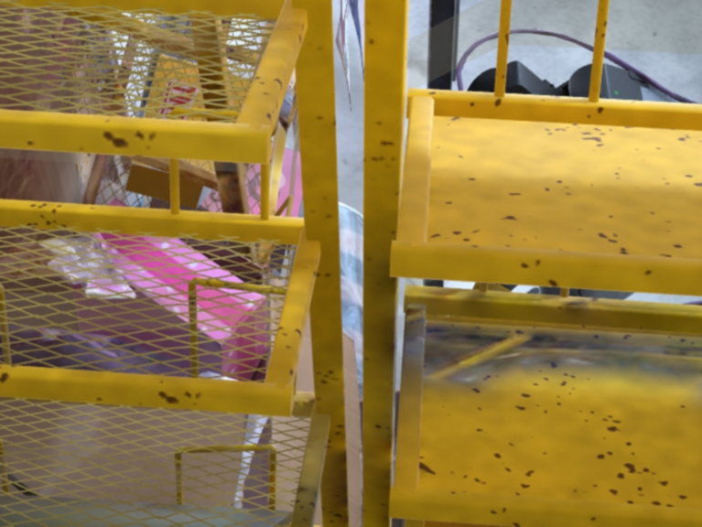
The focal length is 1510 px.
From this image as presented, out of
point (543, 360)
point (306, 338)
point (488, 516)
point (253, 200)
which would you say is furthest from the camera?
point (253, 200)

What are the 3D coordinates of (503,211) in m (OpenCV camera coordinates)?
(0.060, -0.020, 0.595)

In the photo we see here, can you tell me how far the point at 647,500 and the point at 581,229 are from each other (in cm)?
16.3

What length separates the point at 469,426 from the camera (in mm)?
727

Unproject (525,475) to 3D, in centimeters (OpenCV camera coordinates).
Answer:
(8.1, 9.8, 69.5)

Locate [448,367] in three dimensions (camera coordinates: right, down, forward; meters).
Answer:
(0.050, 0.053, 0.771)

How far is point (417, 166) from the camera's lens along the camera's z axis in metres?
0.614

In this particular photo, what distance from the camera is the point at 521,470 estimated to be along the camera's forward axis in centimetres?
69.8

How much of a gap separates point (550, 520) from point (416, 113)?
0.189 m

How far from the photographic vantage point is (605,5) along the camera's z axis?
2.202 ft

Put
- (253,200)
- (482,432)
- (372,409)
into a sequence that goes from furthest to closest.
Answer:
(253,200) > (372,409) > (482,432)

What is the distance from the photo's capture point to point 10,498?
1.022 m

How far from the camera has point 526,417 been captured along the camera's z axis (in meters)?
0.735

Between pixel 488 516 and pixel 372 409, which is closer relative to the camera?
pixel 488 516

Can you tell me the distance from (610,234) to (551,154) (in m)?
0.086

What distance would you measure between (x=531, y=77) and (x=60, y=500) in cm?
74.3

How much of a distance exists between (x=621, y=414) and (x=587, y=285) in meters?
0.218

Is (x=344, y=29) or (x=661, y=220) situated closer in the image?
(x=661, y=220)

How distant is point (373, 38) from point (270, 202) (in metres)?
0.779

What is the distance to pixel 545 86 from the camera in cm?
156.9

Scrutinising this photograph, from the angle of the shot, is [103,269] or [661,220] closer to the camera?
[661,220]

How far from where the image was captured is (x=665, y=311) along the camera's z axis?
2.620 feet

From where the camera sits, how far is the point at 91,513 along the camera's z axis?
100.7 centimetres
